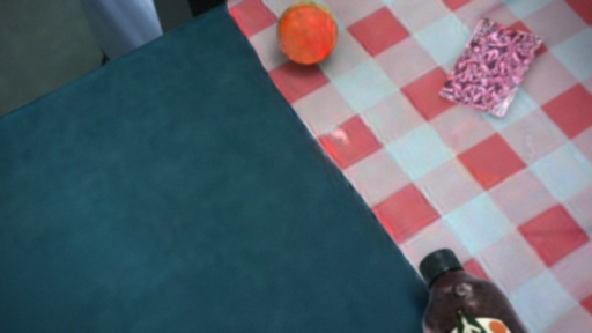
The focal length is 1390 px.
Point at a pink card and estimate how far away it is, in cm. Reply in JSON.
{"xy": [479, 83], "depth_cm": 114.1}
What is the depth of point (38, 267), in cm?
109.6
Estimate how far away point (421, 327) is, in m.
1.03
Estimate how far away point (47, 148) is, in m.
1.16
